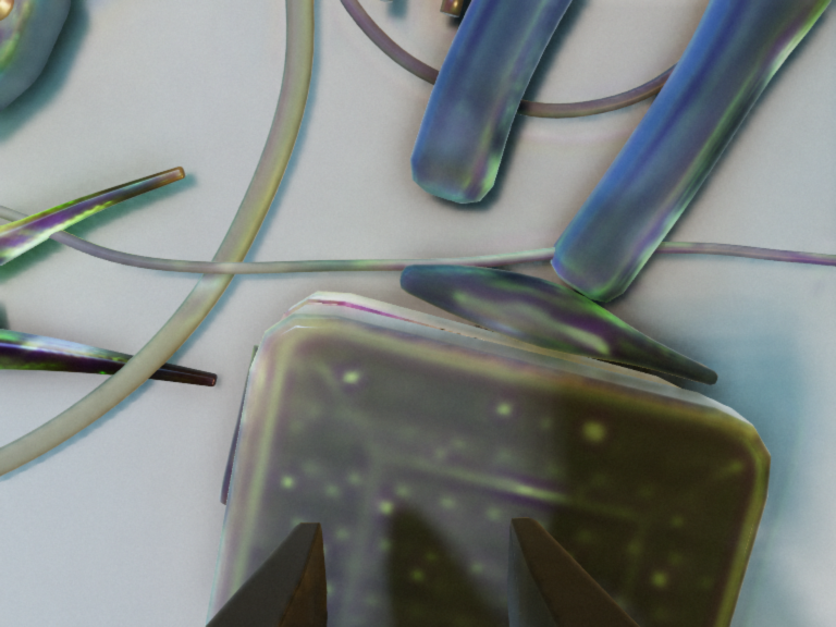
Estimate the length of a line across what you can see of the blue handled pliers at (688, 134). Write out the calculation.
Physical size ≈ 1.6 cm
Edges: (649, 107), (719, 156)
Size in pixels = √((719 − 649)² + (156 − 107)²) = 85 px
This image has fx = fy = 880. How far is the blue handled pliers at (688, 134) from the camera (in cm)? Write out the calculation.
Depth = focal length × physical size ÷ size in pixels = 880 × 1.6 ÷ 85 = 16.6 cm
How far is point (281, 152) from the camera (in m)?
0.168
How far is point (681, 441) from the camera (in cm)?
14.9
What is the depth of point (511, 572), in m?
0.110
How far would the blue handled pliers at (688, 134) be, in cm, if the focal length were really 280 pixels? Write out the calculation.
Depth = focal length × physical size ÷ size in pixels = 280 × 1.6 ÷ 85 = 5.3 cm
